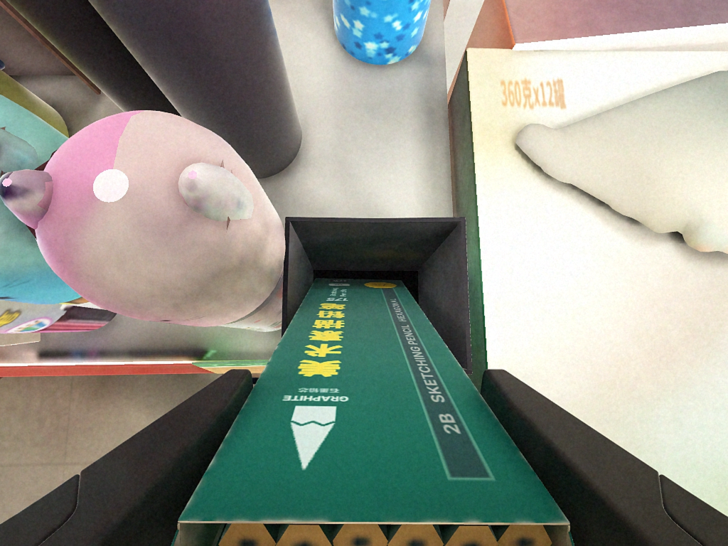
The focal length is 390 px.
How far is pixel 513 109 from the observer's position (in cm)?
22.1

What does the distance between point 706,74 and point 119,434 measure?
186.5 centimetres

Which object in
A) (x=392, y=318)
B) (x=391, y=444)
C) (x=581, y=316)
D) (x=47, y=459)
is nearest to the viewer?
(x=391, y=444)

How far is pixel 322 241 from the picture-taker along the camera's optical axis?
18.3 cm

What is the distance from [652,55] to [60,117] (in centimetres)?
37.5

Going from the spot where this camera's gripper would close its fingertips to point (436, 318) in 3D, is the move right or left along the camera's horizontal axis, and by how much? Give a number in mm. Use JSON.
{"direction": "right", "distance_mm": 38}

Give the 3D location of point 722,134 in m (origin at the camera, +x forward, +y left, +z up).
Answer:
(0.200, -0.182, 0.071)

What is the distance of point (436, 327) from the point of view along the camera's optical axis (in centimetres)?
19.9

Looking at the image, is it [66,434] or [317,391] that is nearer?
[317,391]

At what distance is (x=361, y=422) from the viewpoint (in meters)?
0.07

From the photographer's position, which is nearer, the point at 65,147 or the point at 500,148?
the point at 65,147

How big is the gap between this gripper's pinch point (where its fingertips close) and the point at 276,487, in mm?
34

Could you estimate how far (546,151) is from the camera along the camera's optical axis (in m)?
0.21

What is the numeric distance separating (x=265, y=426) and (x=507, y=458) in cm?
4.1

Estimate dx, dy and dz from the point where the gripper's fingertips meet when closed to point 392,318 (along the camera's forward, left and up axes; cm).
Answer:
(5.7, -1.2, 0.9)

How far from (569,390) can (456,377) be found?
141 mm

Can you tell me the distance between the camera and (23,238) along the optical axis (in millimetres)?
108

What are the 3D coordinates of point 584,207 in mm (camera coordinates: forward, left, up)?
(214, -120, 35)

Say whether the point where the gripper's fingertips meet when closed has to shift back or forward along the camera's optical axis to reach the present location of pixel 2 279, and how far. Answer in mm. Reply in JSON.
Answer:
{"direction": "forward", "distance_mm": 26}

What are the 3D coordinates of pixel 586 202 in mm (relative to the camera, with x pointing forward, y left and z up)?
(215, -122, 38)

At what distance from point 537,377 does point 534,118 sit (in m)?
0.14

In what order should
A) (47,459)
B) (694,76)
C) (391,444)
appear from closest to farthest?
(391,444) → (694,76) → (47,459)

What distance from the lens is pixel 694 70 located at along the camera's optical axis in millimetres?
231

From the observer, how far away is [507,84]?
22.4cm

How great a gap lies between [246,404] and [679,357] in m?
0.23

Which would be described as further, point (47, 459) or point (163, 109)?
point (47, 459)

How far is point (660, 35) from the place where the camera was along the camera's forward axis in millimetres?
227
